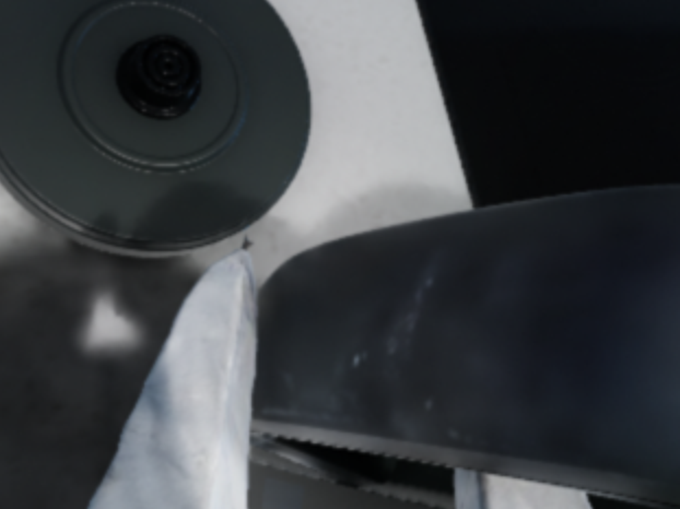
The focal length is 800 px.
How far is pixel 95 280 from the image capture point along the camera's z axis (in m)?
0.315

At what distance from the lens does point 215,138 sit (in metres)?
0.327

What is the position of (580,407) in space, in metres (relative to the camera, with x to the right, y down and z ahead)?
(0.022, 0.014, 0.073)

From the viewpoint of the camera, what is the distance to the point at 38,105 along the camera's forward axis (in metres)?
0.299

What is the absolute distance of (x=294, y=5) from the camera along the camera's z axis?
38.0cm

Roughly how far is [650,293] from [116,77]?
276 mm

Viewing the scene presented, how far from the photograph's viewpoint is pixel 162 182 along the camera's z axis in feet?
1.034

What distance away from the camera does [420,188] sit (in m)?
0.392

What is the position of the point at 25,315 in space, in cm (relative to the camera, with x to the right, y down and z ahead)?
(-11.5, 2.1, 30.1)

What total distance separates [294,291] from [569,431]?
0.062m

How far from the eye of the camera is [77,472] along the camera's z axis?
0.300m

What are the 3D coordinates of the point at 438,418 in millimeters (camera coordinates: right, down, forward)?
(11, 17, 88)

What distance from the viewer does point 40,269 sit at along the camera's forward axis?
1.005 feet

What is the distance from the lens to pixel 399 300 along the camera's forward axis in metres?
0.100

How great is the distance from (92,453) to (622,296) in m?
0.266
